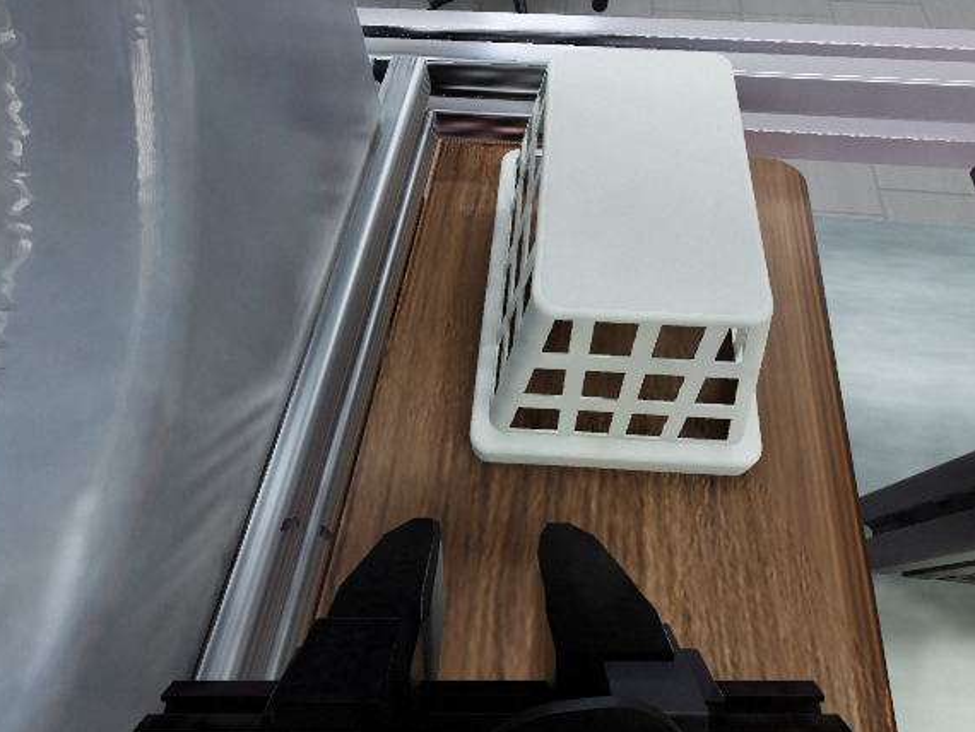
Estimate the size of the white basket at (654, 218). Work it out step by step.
Physical size ≈ 13.8 cm
Opposite edges: (613, 468), (648, 51)
Size in pixels = sqrt((648 - 613)^2 + (468 - 51)^2) = 418 px
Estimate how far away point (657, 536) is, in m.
0.164
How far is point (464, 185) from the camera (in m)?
0.235
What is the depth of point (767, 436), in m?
0.178
